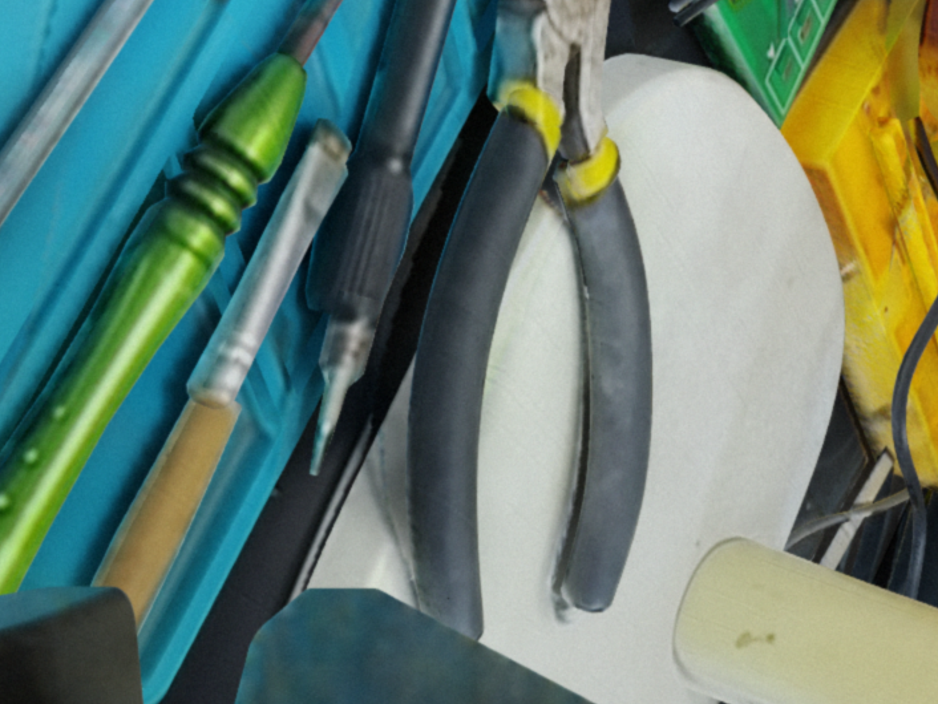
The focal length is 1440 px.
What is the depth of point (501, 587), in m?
0.244
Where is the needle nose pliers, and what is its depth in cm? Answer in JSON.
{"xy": [560, 81], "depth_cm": 21.5}
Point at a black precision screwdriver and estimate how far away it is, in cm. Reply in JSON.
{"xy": [344, 246], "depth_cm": 20.0}
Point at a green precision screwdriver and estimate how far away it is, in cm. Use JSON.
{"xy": [150, 266], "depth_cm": 16.9}
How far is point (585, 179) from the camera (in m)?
0.223
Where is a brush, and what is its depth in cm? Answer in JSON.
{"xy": [239, 340], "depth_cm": 18.6}
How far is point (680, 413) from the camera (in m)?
0.280
